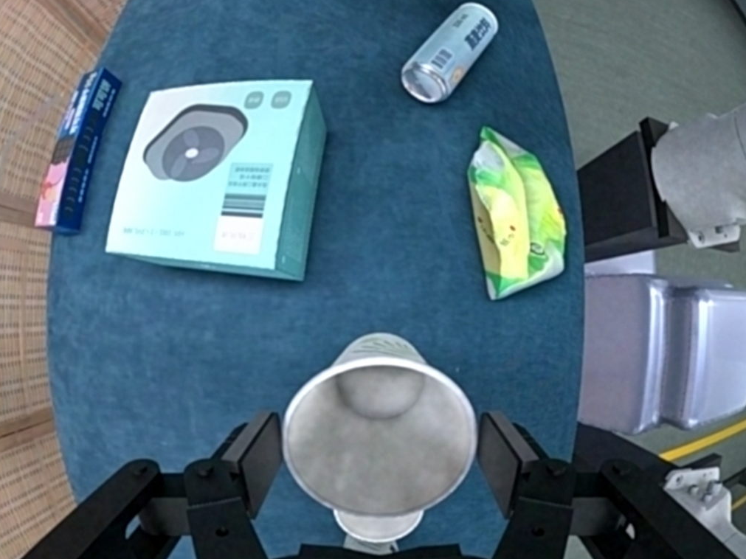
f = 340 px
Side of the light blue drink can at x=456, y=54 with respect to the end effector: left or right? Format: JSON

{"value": "right"}

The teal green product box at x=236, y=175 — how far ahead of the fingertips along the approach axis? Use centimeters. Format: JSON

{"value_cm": 12.7}

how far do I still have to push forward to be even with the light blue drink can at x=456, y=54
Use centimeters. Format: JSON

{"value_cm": 19.3}

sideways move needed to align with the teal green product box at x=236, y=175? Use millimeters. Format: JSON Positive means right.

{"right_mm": -108}

